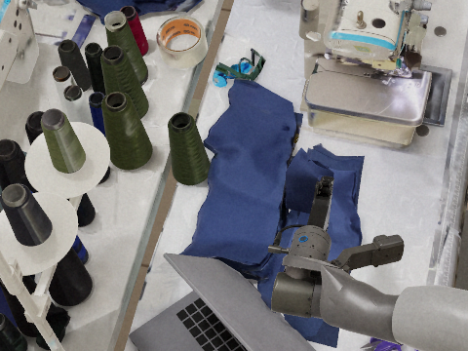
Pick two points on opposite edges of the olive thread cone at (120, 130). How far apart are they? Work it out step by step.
Actual size ≈ 6.7 cm
Edge pixels: (105, 134), (143, 126)
Size in pixels = √((143 - 105)² + (134 - 126)²) = 39 px
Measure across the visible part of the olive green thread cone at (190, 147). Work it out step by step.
Actual size ≈ 6.1 cm
Edge pixels: (169, 150), (204, 146)
Size in pixels = √((204 - 169)² + (150 - 146)²) = 35 px
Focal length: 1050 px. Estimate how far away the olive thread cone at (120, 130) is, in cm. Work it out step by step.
Depth = focal length × actual size / size in pixels = 1050 × 6.7 / 39 = 180.4 cm
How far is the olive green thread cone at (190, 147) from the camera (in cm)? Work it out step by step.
Depth = focal length × actual size / size in pixels = 1050 × 6.1 / 35 = 183.0 cm
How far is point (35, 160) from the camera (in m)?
1.59
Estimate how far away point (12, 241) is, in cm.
151.1
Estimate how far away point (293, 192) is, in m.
1.76
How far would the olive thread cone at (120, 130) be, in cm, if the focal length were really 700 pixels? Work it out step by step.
Depth = focal length × actual size / size in pixels = 700 × 6.7 / 39 = 120.3 cm
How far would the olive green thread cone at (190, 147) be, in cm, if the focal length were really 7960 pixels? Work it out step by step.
Depth = focal length × actual size / size in pixels = 7960 × 6.1 / 35 = 1387.3 cm
